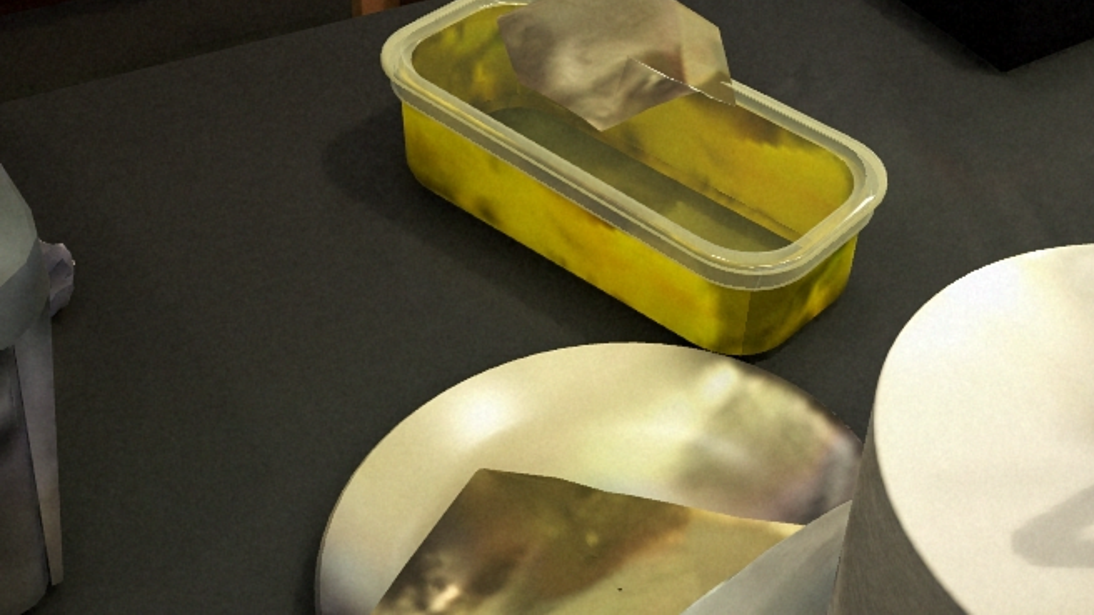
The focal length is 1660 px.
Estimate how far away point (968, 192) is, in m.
0.837
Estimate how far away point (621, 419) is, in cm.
68.6
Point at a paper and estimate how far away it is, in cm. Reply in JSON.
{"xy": [599, 35], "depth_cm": 81.1}
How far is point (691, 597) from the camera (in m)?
0.597
